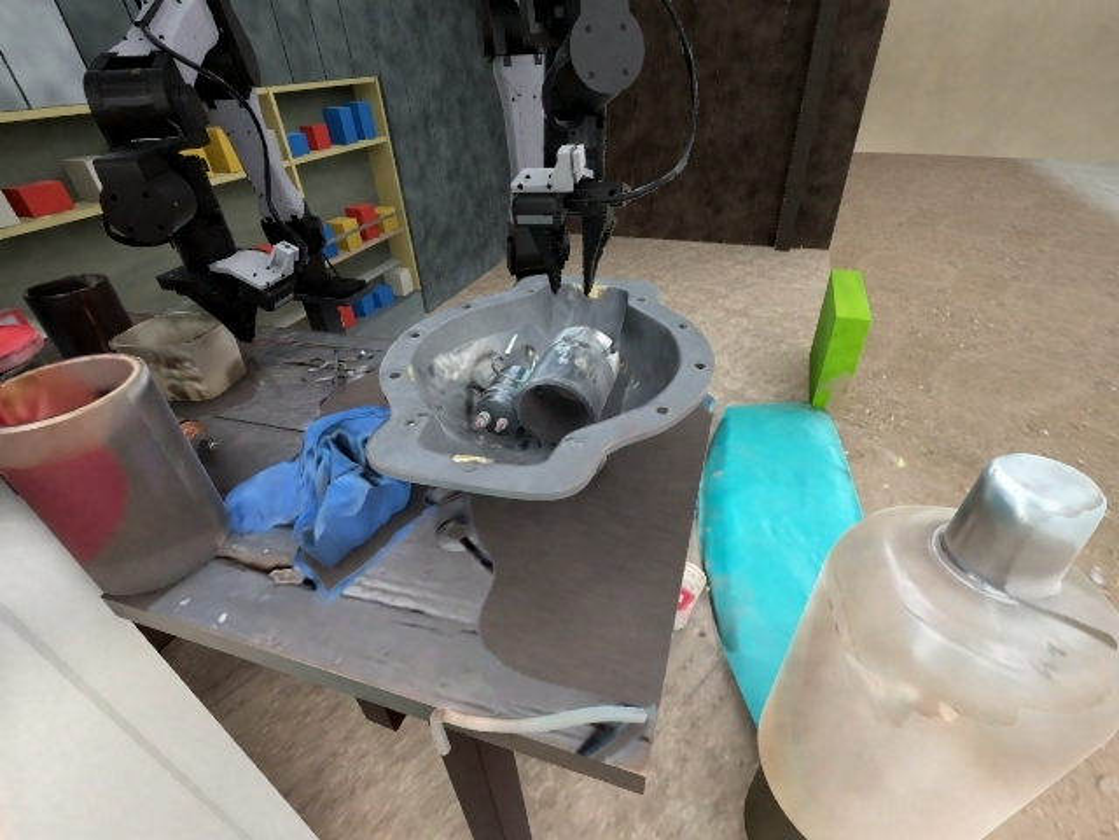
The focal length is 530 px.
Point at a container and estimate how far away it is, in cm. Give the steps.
Location: (1046, 529)
Edges: (986, 586), (1057, 462)
Size in pixels = sqrt((1057 - 986)^2 + (586 - 462)^2) = 143 px
Real size ≈ 11.8 cm
Distance from the camera = focal length * real size / size in pixels = 530 * 11.8 / 143 = 43.7 cm
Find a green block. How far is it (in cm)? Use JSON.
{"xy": [843, 356], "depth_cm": 166.3}
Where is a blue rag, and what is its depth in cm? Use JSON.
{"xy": [361, 499], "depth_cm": 44.7}
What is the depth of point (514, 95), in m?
0.666
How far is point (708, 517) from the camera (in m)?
1.396
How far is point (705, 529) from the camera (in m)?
1.363
